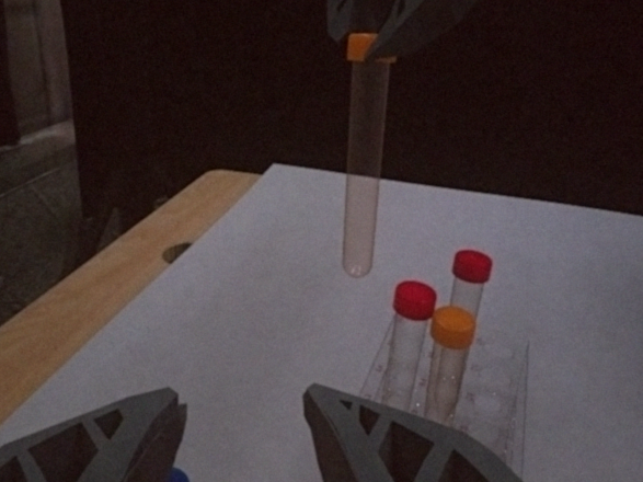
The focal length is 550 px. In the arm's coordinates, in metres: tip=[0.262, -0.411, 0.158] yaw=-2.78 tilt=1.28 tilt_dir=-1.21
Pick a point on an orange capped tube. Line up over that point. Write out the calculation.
Orange capped tube: pixel (358, 210)
Where the gripper would land: below the picture
Gap right in the picture ≈ 0.048 m
Gap up in the picture ≈ 0.133 m
Picture right, in the arm's axes = (cos(yaw), sin(yaw)) = (cos(-2.78), sin(-2.78)) = (-0.935, -0.354)
Picture up, in the arm's axes = (-sin(yaw), cos(yaw)) = (0.354, -0.935)
Move = gap right × picture right + gap up × picture up = 0.048 × (-0.935, -0.354) + 0.133 × (0.354, -0.935) = (0.002, -0.141) m
Target = tip + move = (0.262, -0.411) + (0.002, -0.141) = (0.264, -0.552) m
Length of the move = √(0.002² + (-0.141)²) = 0.141 m
Lined up before moving (within 0.02 m)? 0.141 ≥ 0.02, so no
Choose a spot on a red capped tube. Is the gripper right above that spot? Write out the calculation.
Red capped tube: pixel (401, 356)
Where the gripper would land: below the picture
Gap right in the picture ≈ 0.077 m
Gap up in the picture ≈ 0.131 m
Picture right, in the arm's axes = (cos(yaw), sin(yaw)) = (cos(-2.78), sin(-2.78)) = (-0.935, -0.354)
Picture up, in the arm's axes = (-sin(yaw), cos(yaw)) = (0.354, -0.935)
Move = gap right × picture right + gap up × picture up = 0.077 × (-0.935, -0.354) + 0.131 × (0.354, -0.935) = (-0.026, -0.150) m
Target = tip + move = (0.262, -0.411) + (-0.026, -0.150) = (0.236, -0.561) m
Length of the move = √((-0.026)² + (-0.150)²) = 0.152 m
Lined up (within 0.02 m)? 0.152 ≥ 0.02, so no
